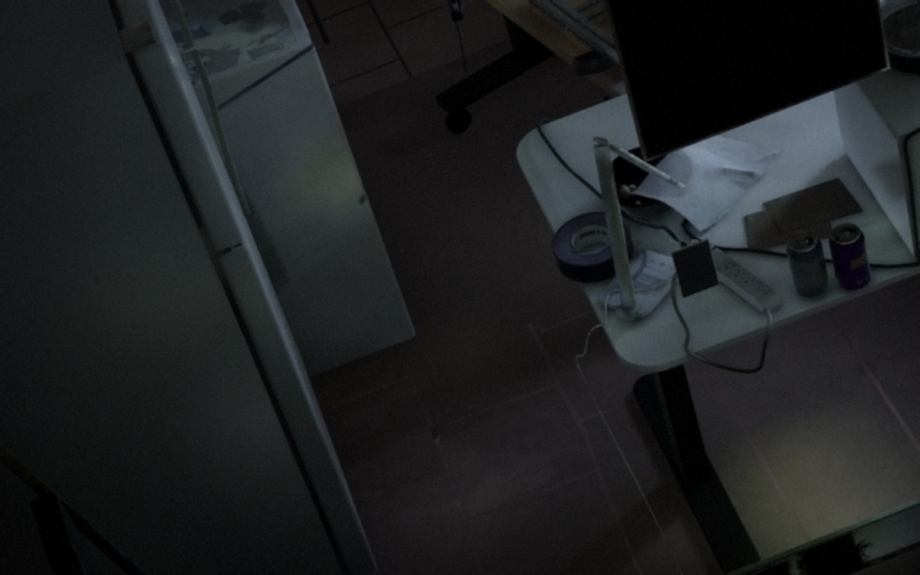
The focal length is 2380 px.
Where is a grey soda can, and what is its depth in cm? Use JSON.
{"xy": [809, 266], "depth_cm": 436.6}
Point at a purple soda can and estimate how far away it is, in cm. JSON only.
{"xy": [849, 238], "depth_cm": 434.8}
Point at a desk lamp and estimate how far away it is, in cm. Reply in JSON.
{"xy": [650, 267], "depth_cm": 457.9}
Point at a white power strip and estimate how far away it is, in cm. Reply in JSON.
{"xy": [755, 287], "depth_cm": 443.4}
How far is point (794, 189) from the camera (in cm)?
466.1
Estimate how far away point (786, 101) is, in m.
4.08
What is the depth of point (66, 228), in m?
4.34
